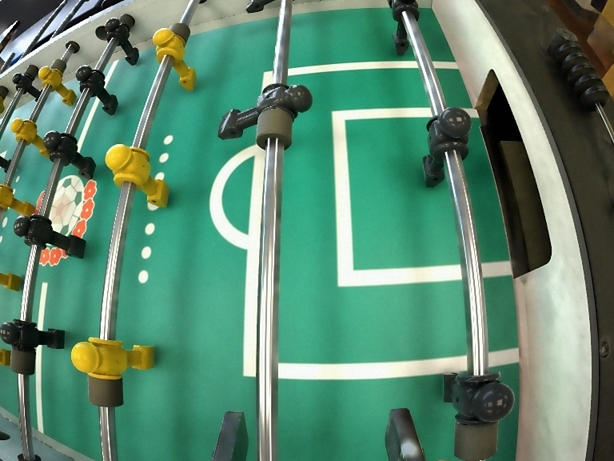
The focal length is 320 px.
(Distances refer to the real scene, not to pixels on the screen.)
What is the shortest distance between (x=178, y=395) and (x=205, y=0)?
0.561 metres

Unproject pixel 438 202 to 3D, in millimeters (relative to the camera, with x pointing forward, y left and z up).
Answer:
(306, -135, 29)

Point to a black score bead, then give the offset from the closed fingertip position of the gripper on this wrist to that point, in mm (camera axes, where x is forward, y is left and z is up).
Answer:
(596, 96), offset (53, -232, 187)

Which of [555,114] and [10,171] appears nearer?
[555,114]

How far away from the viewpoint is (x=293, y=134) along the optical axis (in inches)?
14.11

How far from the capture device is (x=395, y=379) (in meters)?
0.258

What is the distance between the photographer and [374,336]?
0.274m

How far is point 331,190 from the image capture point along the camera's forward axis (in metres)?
0.328

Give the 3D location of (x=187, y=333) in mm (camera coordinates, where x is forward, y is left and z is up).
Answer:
(301, 123, -106)

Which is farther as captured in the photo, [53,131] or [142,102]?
[142,102]

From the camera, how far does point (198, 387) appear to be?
280 millimetres

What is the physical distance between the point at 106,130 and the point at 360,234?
1.404 feet

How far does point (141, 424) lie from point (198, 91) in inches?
17.27

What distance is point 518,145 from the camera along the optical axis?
1.158 ft

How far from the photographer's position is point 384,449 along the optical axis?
0.777 feet

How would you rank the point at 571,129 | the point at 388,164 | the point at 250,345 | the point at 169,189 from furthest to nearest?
the point at 169,189 → the point at 388,164 → the point at 250,345 → the point at 571,129

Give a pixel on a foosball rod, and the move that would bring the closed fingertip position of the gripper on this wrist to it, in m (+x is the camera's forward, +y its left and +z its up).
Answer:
[127, 159], offset (0.145, 0.171, 0.143)

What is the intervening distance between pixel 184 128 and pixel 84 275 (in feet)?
0.784

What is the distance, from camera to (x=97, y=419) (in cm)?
27.9
